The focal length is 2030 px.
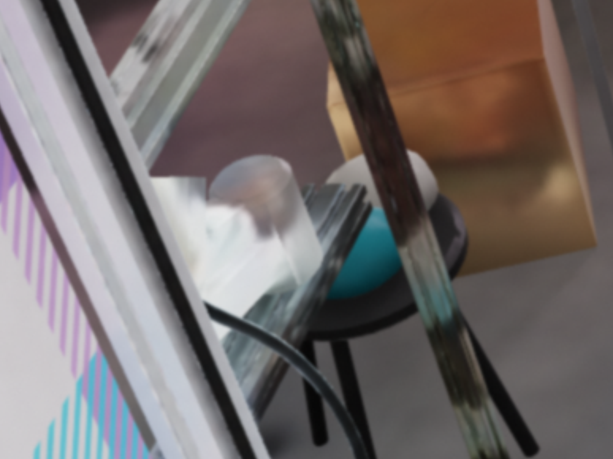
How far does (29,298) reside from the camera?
2.555ft

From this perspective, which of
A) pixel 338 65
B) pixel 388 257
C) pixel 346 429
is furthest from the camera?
pixel 388 257

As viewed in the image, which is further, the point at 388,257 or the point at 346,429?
the point at 388,257

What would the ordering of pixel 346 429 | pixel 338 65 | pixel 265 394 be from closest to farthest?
pixel 346 429 < pixel 265 394 < pixel 338 65

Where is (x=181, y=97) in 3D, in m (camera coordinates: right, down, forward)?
(-0.097, -0.102, 1.575)

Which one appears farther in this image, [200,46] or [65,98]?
[200,46]

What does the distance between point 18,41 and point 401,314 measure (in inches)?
64.71

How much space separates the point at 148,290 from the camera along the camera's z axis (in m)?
0.794

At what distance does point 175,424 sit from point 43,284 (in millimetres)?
101

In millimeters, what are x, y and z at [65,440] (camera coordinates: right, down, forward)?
(-95, 83, 801)

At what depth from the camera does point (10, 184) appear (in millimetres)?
767

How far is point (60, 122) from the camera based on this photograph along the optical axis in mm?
750

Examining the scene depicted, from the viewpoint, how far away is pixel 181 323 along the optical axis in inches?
32.70

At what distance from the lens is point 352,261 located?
2.344 metres

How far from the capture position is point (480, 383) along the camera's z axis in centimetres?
210.3

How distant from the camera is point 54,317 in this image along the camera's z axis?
0.794m

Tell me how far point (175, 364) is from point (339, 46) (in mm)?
1071

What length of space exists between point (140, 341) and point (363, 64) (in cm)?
105.8

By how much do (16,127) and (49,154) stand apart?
19mm

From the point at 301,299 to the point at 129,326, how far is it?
34.05 inches

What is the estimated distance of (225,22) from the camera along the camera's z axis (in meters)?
1.639

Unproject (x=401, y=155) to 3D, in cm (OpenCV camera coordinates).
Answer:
(9.0, -7.0, 193.6)

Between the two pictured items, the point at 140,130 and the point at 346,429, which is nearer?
the point at 346,429
